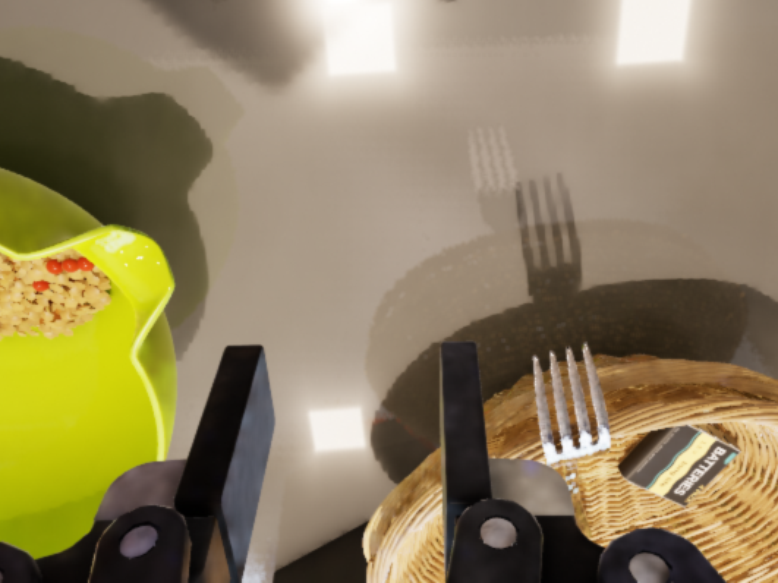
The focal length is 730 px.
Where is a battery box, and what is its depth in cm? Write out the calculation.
Pixel: (674, 454)
Opposite edges: (646, 490), (710, 426)
Apparent span = √((710 - 646)² + (490 - 426)²) = 91 px
Physical span ≈ 4.5 cm
Distance from the camera = focal length × physical span / apparent span = 730 × 4.5 / 91 = 36.1 cm
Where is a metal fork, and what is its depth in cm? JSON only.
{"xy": [567, 462], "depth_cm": 27.6}
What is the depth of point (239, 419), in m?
0.12
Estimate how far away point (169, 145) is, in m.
0.30
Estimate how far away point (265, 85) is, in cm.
29.4
